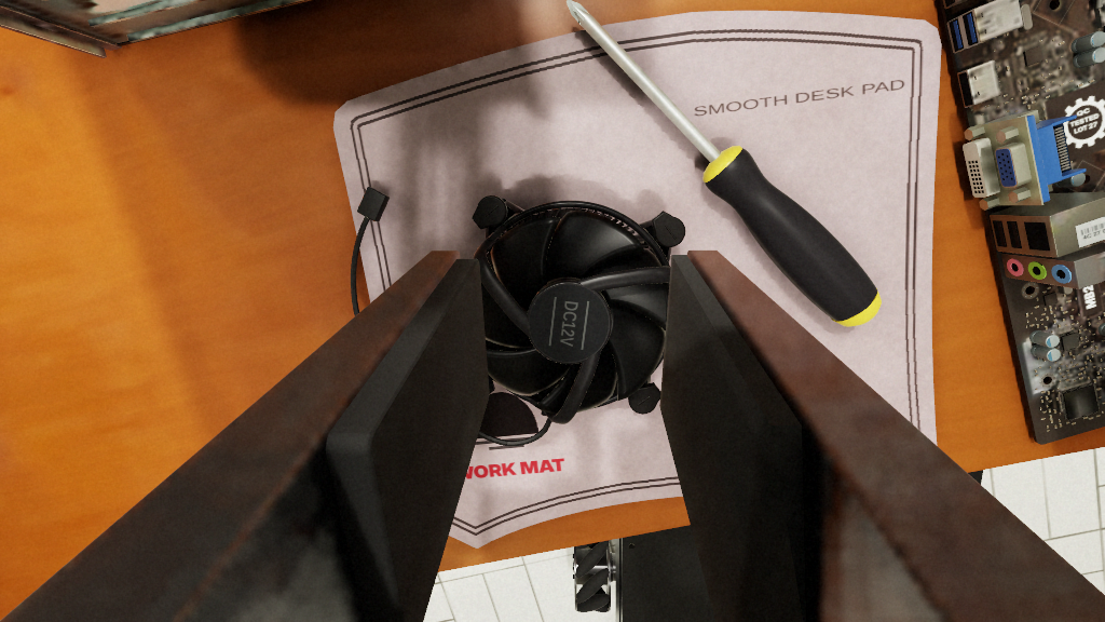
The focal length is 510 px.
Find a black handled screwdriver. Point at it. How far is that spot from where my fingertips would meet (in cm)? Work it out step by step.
Where the fingertips would meet: pixel (572, 331), depth ≈ 7.4 cm
Black handled screwdriver: pixel (846, 282), depth ≈ 21.4 cm
Ahead = object depth − fingertip depth = 21.4 − 7.4 = 14.0 cm
Right of the fingertips ≈ 12.1 cm
Down from the fingertips ≈ -1.5 cm
Straight-line distance = √(ahead² + right² + down²) = √(14.0² + 12.1² + (-1.5)²) = 18.6 cm
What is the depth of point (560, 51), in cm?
22.4
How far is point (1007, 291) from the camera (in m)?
0.23
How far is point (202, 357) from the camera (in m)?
0.26
